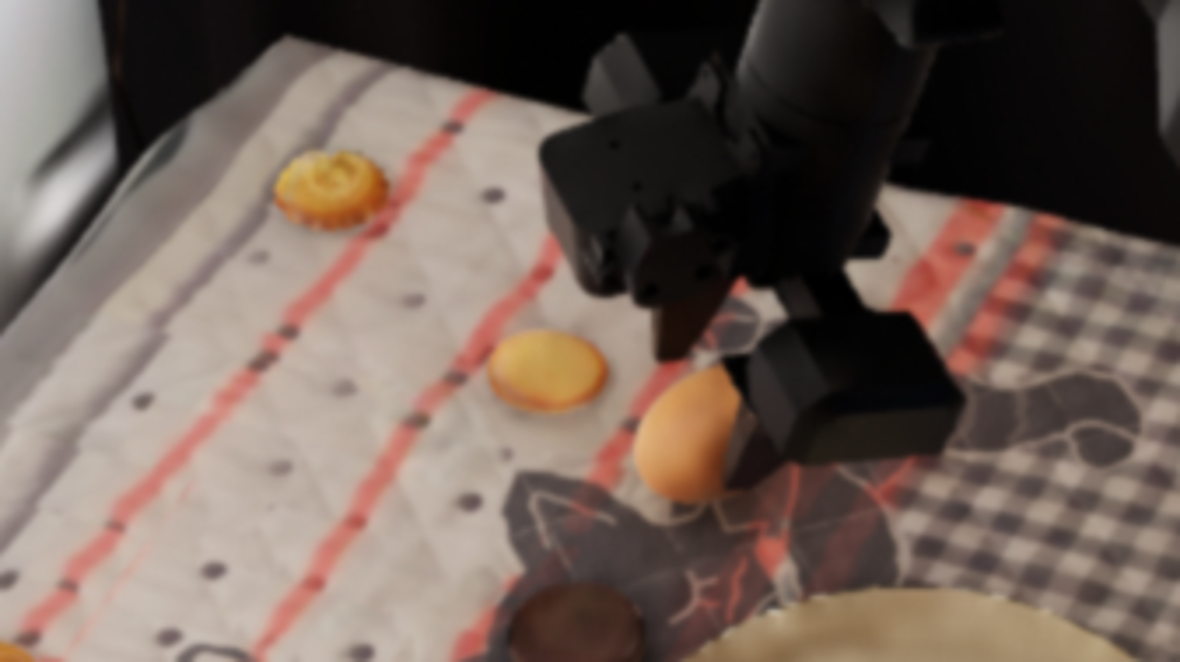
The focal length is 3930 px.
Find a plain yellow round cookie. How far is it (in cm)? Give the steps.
Position in the image: (565, 380)
Edge pixels: (486, 371), (609, 371)
Span in pixels = 609 - 486 = 123 px
Actual span ≈ 4.4 cm
Distance = focal length * actual span / span in pixels = 3930 * 4.4 / 123 = 140.6 cm
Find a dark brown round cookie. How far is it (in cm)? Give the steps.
Position in the image: (604, 632)
Edge pixels: (507, 637), (644, 637)
Span in pixels = 644 - 507 = 137 px
Actual span ≈ 4.5 cm
Distance = focal length * actual span / span in pixels = 3930 * 4.5 / 137 = 129.1 cm
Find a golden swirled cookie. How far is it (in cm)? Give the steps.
Position in the image: (323, 180)
Edge pixels: (276, 190), (392, 190)
Span in pixels = 392 - 276 = 116 px
Actual span ≈ 4.4 cm
Distance = focal length * actual span / span in pixels = 3930 * 4.4 / 116 = 149.1 cm
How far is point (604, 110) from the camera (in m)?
1.327
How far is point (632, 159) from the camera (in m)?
1.245
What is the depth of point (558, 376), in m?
1.399
